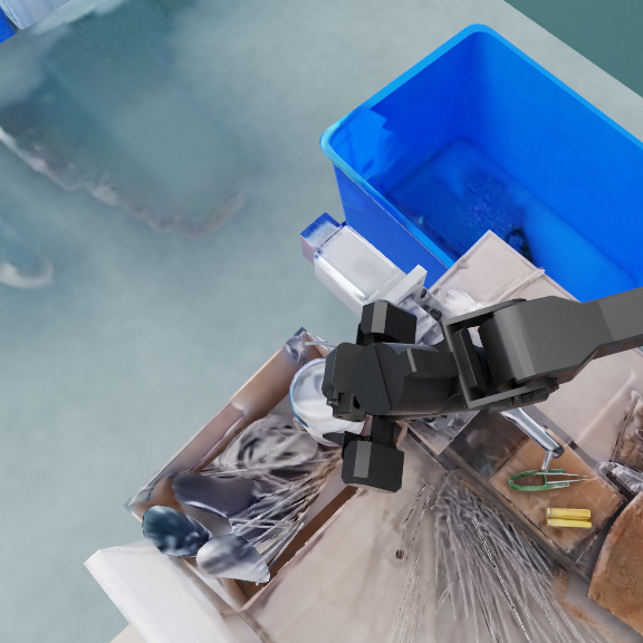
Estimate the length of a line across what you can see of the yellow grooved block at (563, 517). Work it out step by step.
Actual span ≈ 5.0 cm
Opposite edges: (546, 517), (589, 517)
Span in the image = 589 − 546 = 43 px
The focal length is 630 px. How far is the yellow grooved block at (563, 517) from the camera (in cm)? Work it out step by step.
Distance = focal length × actual span ÷ span in the image = 630 × 5.0 ÷ 43 = 73.3 cm
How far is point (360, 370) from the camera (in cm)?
50.9
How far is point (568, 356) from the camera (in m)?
0.479
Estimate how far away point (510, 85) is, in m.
1.282
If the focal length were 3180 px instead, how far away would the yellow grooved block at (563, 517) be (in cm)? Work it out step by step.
Distance = focal length × actual span ÷ span in the image = 3180 × 5.0 ÷ 43 = 369.8 cm
